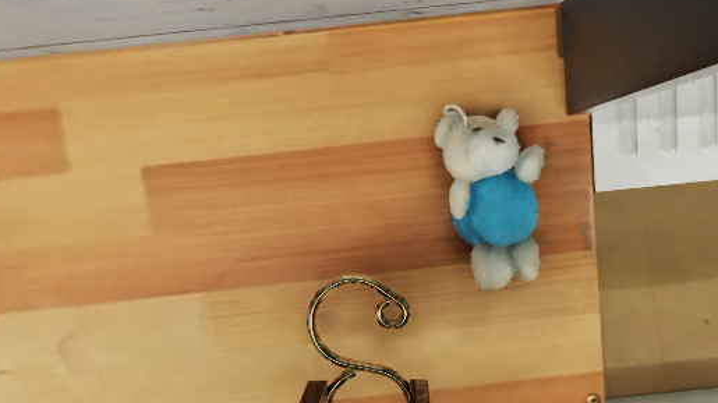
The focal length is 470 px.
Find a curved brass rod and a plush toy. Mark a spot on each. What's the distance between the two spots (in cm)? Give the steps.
Curved brass rod: pixel (385, 371), depth ≈ 18.0 cm
Plush toy: pixel (484, 148), depth ≈ 17.6 cm
Offset across the image ≈ 9.2 cm
Depth offset = 18.0 - 17.6 = 0.4 cm
Straight-line distance = √(offset across the image² + depth offset²) = √(9.2² + 0.4²) = 9.2 cm
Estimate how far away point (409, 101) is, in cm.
21.0
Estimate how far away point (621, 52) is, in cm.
15.7
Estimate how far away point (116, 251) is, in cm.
21.7
